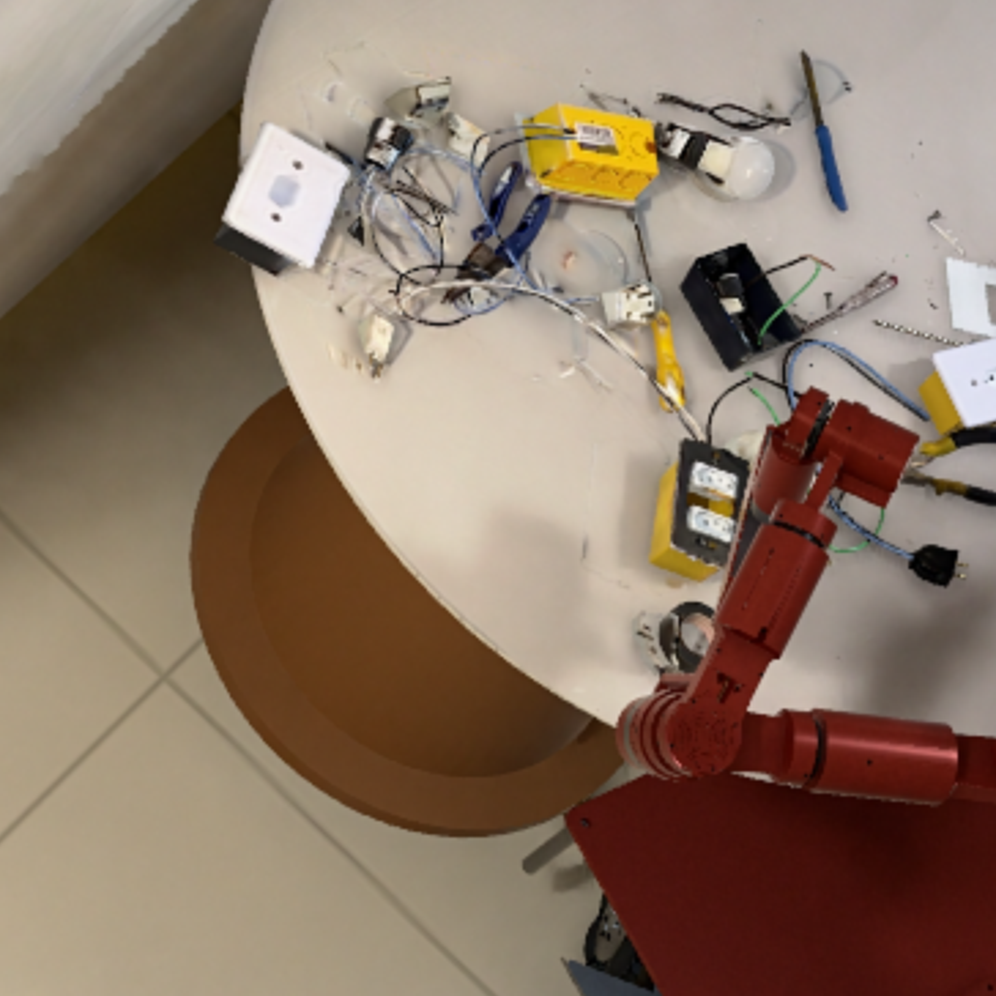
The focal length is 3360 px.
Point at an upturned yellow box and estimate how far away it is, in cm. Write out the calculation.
Pixel: (614, 149)
Edges: (519, 151), (656, 156)
Apparent size = sqrt((656 - 519)**2 + (156 - 151)**2) = 137 px
True size ~ 12.7 cm
Depth = focal length * true size / apparent size = 3360 * 12.7 / 137 = 311.5 cm
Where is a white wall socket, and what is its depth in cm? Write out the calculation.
Pixel: (950, 395)
Edges: (974, 342), (995, 426)
Apparent size = sqrt((995 - 974)**2 + (426 - 342)**2) = 87 px
True size ~ 8.7 cm
Depth = focal length * true size / apparent size = 3360 * 8.7 / 87 = 336.0 cm
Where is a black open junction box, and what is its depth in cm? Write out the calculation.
Pixel: (745, 346)
Edges: (735, 243), (793, 342)
Apparent size = sqrt((793 - 735)**2 + (342 - 243)**2) = 115 px
True size ~ 10.7 cm
Depth = focal length * true size / apparent size = 3360 * 10.7 / 115 = 312.6 cm
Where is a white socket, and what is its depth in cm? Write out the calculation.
Pixel: (296, 179)
Edges: (257, 266), (307, 145)
Apparent size = sqrt((307 - 257)**2 + (266 - 145)**2) = 131 px
True size ~ 11.8 cm
Depth = focal length * true size / apparent size = 3360 * 11.8 / 131 = 302.7 cm
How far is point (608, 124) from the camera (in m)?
3.117
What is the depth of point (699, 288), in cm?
312.4
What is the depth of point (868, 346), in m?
3.223
